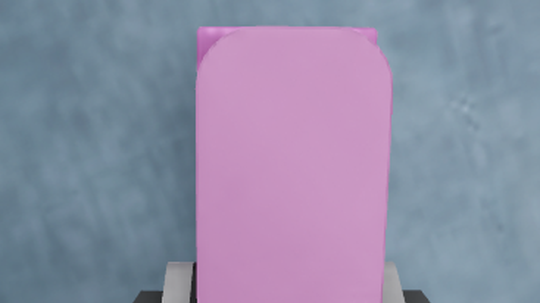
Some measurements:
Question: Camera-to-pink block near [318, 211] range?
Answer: About 90 millimetres

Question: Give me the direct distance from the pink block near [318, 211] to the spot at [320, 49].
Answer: About 23 millimetres

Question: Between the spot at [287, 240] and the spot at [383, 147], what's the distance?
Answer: About 20 millimetres

